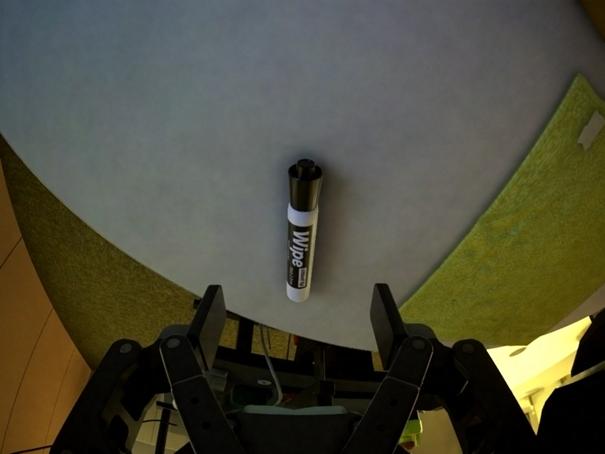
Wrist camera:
How far do I shift left or right to line up with the dry-erase marker at pixel (306, 231)? [cm] Use signs: + is right.
Answer: +0.5
The light grey cord at pixel (269, 363): nearer than 50 cm to the end effector's fingertips?
Answer: Yes
What would it take, sideways and vertically, for the arm to point at point (447, 218)? [cm] Use signs: + is right and up.
Answer: [+10.9, +1.5]
Measure how far the dry-erase marker at pixel (306, 231) sits above or below the gripper's centerline in the wrist view. [cm] Use signs: + is up.
Answer: +1.4
In your own frame, how far and which ways do you need to move to touch point (321, 318)? [cm] Count right and up and forward as positive.
Answer: [+2.1, -11.0, +10.2]
How far is point (513, 85) from my fingertips? [cm]
Answer: 17.5
